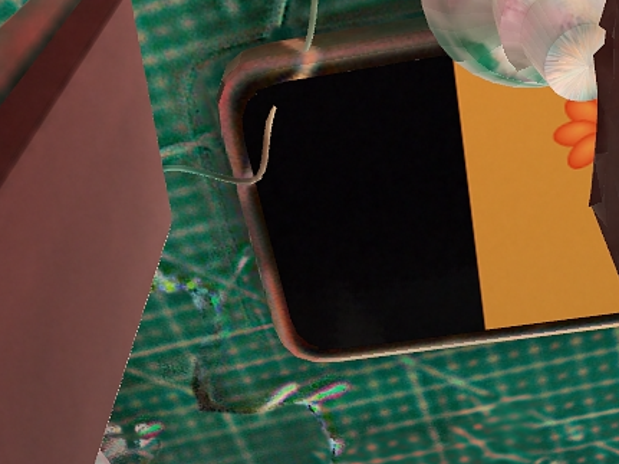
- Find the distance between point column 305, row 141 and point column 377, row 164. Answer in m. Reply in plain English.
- approx 0.015 metres
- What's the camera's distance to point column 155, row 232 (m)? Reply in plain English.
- Somewhere near 0.077 metres.
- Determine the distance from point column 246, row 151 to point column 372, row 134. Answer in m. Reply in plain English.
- It comes to 0.025 metres.
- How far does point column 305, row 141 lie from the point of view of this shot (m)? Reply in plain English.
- Estimated at 0.183 metres.
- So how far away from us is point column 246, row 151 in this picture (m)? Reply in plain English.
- Looks like 0.185 metres.
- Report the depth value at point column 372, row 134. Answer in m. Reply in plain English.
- It's 0.182 metres away.
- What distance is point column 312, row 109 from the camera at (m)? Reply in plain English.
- 0.180 metres or so.
